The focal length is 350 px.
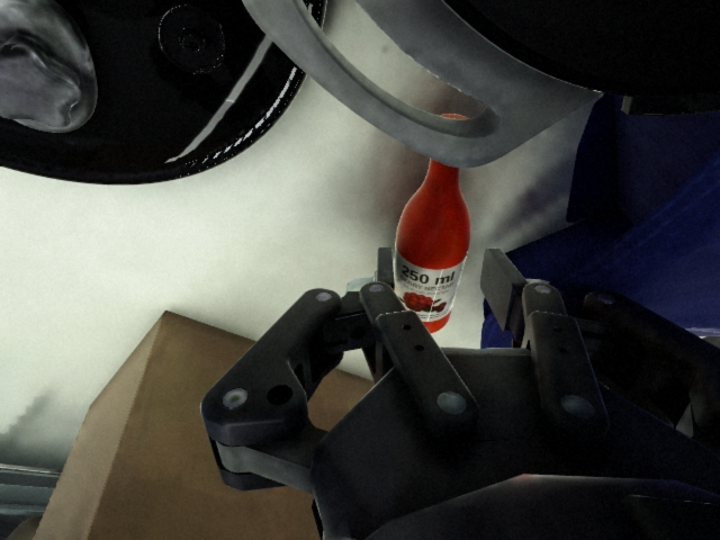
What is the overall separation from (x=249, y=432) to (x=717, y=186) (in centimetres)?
12.7

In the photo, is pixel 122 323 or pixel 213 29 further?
pixel 122 323

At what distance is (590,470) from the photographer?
0.07 m

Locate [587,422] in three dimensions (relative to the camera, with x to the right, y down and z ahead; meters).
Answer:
(0.044, 0.030, 0.069)

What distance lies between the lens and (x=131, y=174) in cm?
11.7

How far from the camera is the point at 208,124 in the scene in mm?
110

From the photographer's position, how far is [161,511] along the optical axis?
15.1cm

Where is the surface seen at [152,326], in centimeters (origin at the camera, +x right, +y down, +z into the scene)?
(-12.6, 3.5, 21.5)

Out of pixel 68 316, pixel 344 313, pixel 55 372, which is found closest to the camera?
pixel 344 313

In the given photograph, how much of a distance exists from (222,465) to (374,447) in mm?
41

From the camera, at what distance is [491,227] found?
0.18m

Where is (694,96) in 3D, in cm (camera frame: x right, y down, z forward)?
(4.6, -2.4, 4.8)

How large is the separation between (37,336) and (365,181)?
221 millimetres

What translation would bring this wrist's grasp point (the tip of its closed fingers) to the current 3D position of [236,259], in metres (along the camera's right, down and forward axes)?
(-0.100, -0.003, 0.011)

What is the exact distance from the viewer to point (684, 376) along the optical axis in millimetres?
92

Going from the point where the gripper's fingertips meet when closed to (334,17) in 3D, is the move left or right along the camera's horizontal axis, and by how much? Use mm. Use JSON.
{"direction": "left", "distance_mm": 45}

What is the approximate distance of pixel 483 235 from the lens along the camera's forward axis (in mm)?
184

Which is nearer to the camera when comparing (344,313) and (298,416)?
(298,416)

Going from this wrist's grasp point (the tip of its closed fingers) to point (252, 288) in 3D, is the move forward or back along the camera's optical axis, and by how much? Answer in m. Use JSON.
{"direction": "forward", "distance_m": 0.028}

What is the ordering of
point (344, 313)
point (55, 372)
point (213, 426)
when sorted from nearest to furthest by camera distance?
point (213, 426)
point (344, 313)
point (55, 372)

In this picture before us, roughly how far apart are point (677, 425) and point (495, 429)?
0.06 metres

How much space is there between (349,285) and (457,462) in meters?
0.08

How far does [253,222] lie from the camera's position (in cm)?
16.5

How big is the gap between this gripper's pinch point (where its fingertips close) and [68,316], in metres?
0.21

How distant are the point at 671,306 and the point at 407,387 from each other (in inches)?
4.45

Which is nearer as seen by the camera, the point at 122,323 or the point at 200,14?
the point at 200,14

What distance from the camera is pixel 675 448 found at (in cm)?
7.1
